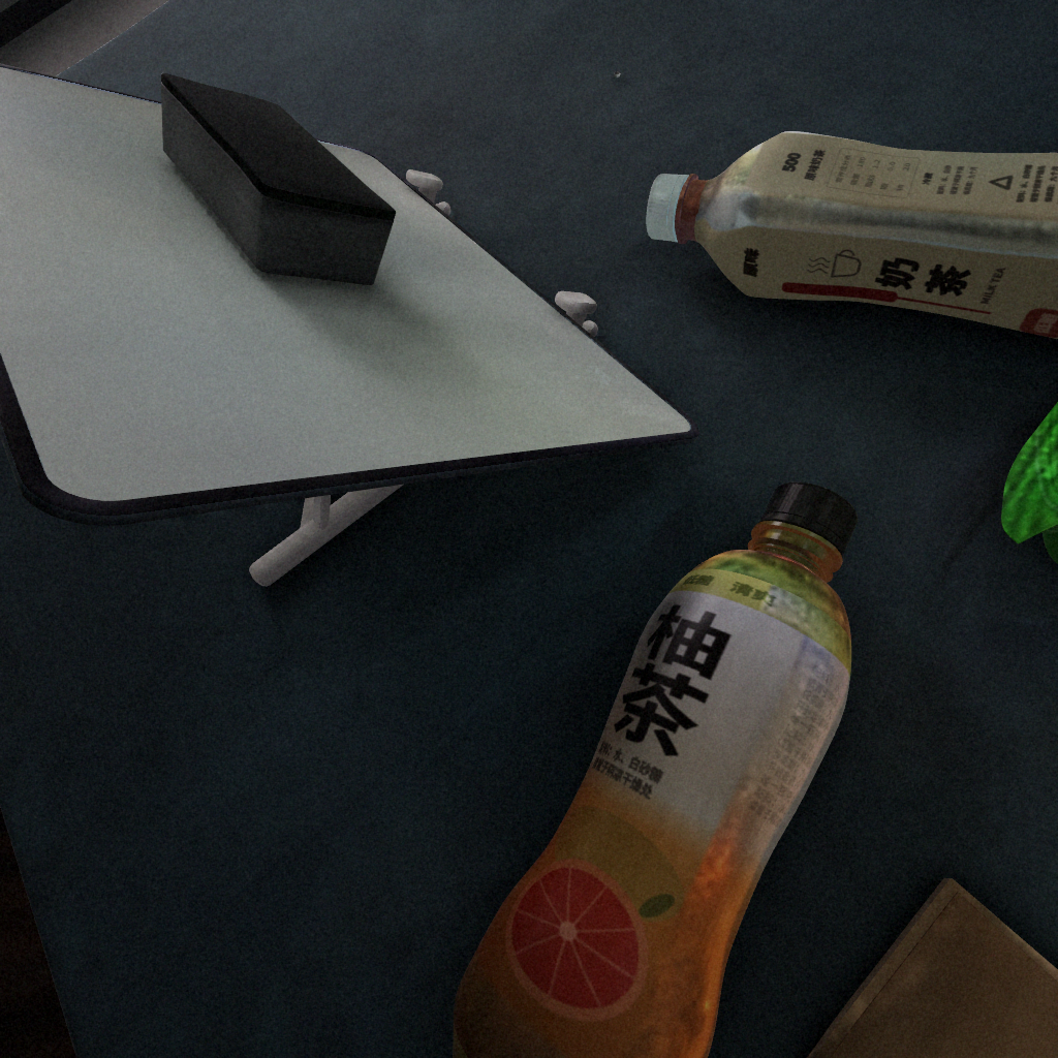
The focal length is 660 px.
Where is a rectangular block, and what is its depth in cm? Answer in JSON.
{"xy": [281, 223], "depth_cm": 21.8}
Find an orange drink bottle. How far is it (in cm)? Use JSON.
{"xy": [684, 748], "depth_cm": 18.6}
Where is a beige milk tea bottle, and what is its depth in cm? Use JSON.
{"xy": [851, 227], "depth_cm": 27.0}
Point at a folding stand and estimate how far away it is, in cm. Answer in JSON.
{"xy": [345, 509], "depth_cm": 31.1}
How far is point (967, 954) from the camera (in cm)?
19.3
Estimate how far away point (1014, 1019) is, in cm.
18.4
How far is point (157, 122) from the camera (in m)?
0.309
